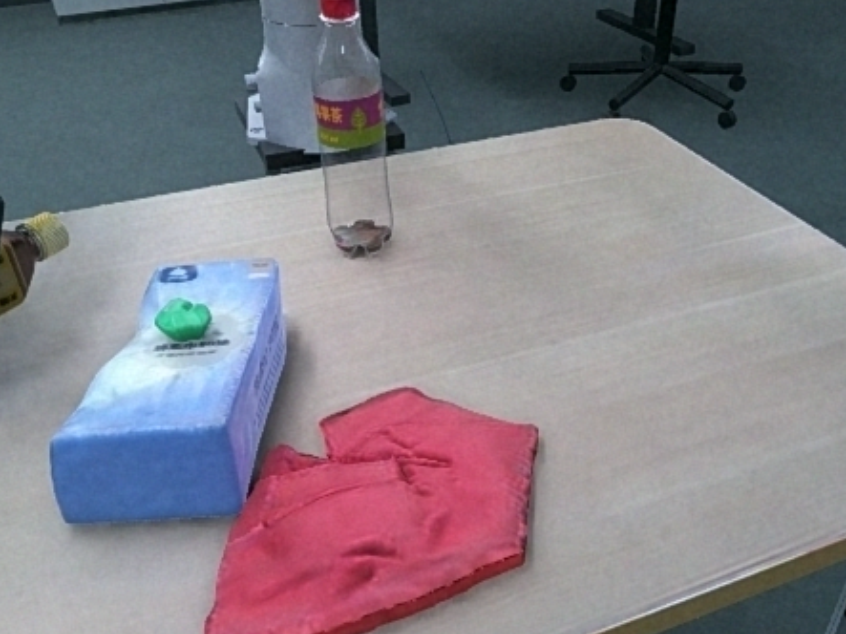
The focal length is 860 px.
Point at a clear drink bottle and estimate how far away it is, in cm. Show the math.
Location: (346, 58)
Endpoints: (340, 19), (360, 244)
Apparent span = √((360 − 340)² + (244 − 19)²) = 226 px
Physical span ≈ 20.0 cm
Distance = focal length × physical span / apparent span = 860 × 20.0 / 226 = 76.1 cm
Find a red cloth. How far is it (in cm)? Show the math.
Location: (337, 537)
Endpoints: (217, 574), (536, 449)
Apparent span = √((536 − 217)² + (574 − 449)²) = 343 px
Physical span ≈ 22.4 cm
Distance = focal length × physical span / apparent span = 860 × 22.4 / 343 = 56.2 cm
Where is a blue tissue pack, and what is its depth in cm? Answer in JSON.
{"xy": [188, 443], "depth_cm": 52.6}
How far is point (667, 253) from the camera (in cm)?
84.6
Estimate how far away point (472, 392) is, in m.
0.673
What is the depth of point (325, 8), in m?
0.717
